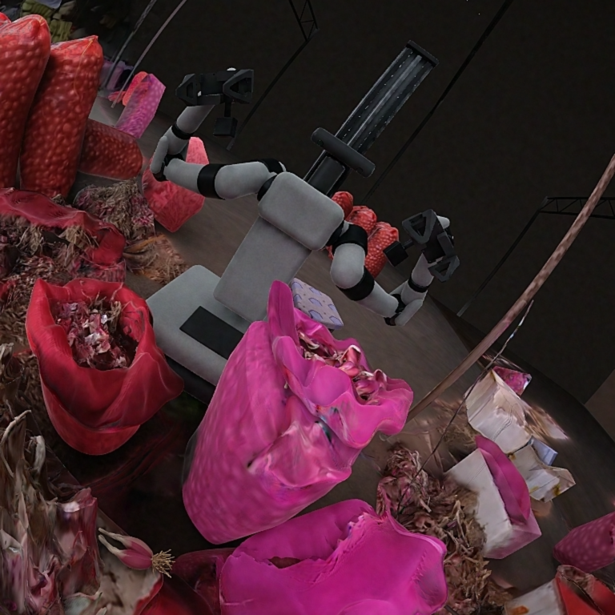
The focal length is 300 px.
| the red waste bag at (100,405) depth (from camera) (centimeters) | 39.1 |
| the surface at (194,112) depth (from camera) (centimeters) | 60.4 |
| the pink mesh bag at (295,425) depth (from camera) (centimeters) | 37.2 |
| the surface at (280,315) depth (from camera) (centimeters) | 53.0 |
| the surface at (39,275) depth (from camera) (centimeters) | 70.8 |
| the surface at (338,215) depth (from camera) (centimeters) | 70.9 |
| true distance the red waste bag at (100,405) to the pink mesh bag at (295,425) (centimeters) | 31.7 |
